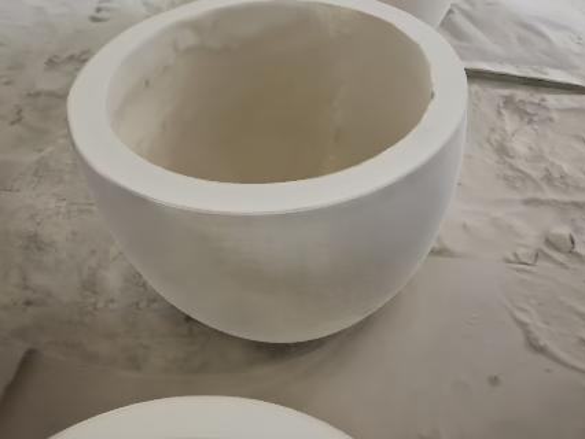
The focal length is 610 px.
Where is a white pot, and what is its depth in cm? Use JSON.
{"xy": [216, 191], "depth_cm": 28.2}
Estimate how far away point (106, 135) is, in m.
0.312
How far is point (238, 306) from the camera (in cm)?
32.5
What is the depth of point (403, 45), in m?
0.394
